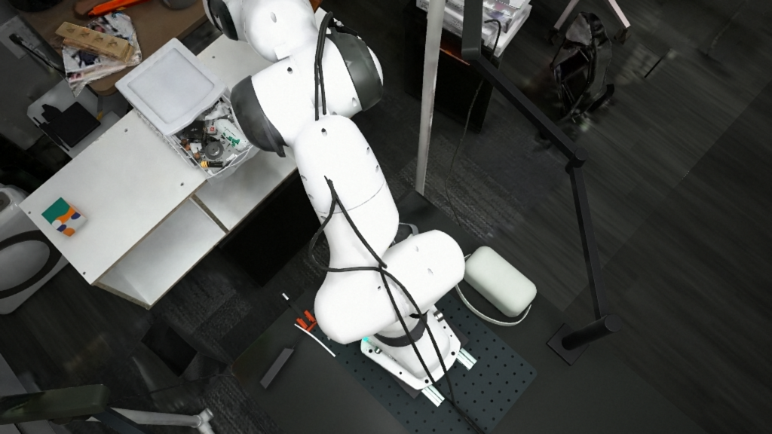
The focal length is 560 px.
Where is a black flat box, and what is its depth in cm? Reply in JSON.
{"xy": [69, 122], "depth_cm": 193.2}
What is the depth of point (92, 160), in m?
1.400
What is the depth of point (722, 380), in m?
1.970
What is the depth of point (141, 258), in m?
1.626
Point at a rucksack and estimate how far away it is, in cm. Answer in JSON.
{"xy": [580, 56], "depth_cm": 217.8}
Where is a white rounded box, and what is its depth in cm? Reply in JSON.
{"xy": [507, 293], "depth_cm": 117.1}
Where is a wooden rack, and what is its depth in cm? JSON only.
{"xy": [85, 41], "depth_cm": 156.2}
